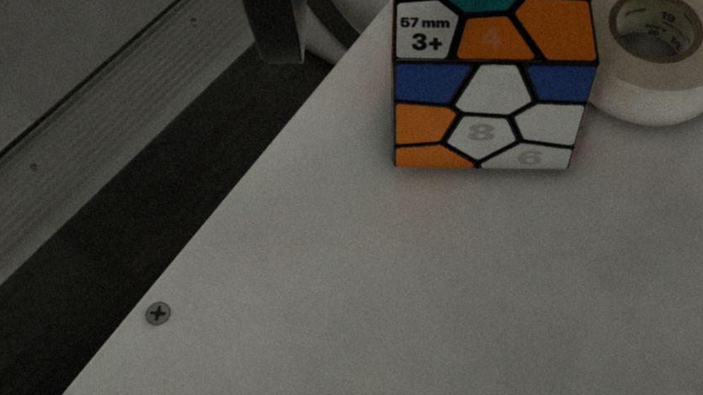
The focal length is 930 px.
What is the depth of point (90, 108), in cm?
127.5
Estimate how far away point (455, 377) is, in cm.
26.1
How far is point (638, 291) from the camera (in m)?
0.277
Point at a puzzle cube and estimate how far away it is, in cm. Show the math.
Pixel: (510, 19)
Endpoints: (392, 41), (597, 43)
Size in the image = √((597 - 392)² + (43 - 41)²) = 205 px
Real size ≈ 5.7 cm
Depth = focal length × real size / size in the image = 930 × 5.7 / 205 = 25.9 cm
